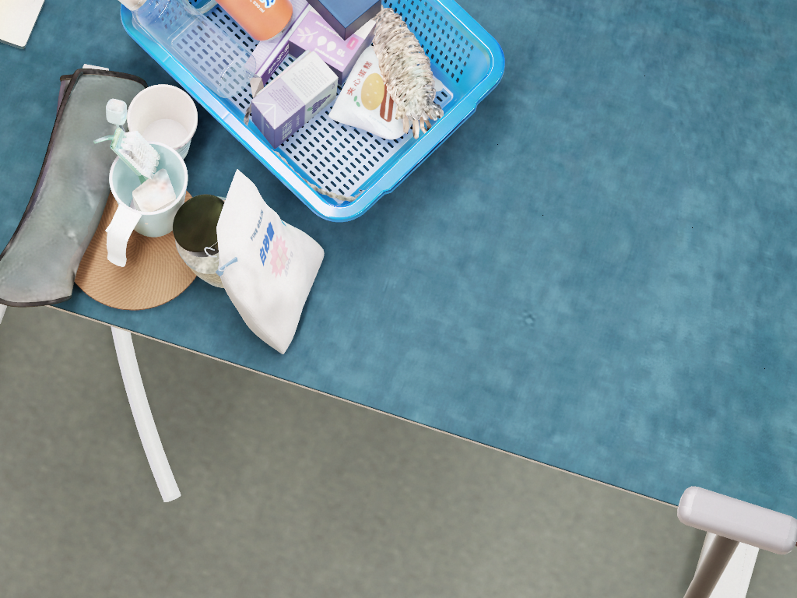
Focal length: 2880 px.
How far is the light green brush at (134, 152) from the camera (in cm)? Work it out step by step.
True size ≈ 3.1 cm
Opposite edges: (125, 162), (147, 140)
Apparent size = √((147 - 125)² + (162 - 140)²) = 31 px
Distance = focal length × true size / apparent size = 2880 × 3.1 / 31 = 288.0 cm
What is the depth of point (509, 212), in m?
3.08
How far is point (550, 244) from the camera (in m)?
3.08
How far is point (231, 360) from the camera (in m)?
3.03
